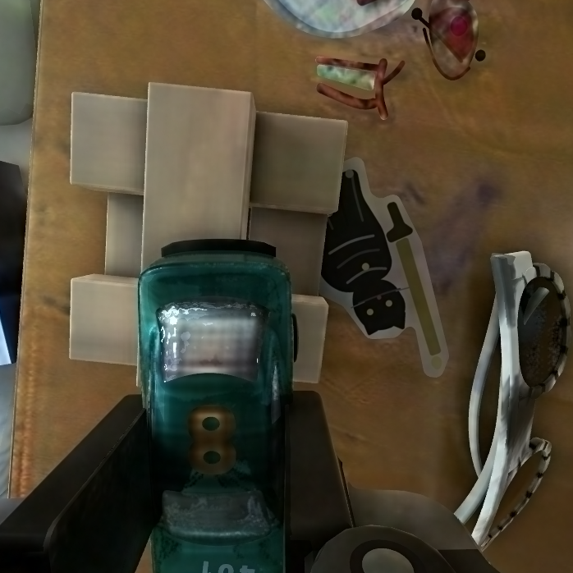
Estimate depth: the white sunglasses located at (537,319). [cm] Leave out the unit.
14.0
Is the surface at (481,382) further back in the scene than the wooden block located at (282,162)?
Yes.
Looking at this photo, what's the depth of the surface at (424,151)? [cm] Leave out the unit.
15.4
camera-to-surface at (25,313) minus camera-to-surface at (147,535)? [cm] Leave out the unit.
9.5
